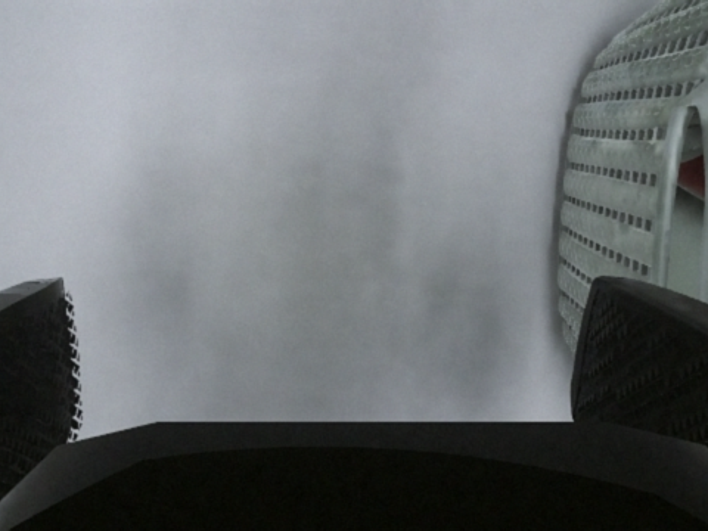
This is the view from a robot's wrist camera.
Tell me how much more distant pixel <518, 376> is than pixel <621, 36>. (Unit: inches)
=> 1.6
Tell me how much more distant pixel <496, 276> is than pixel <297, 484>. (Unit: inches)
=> 9.6
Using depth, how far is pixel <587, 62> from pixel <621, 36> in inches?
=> 0.9
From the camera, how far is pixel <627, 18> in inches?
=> 9.9
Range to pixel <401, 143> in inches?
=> 9.7
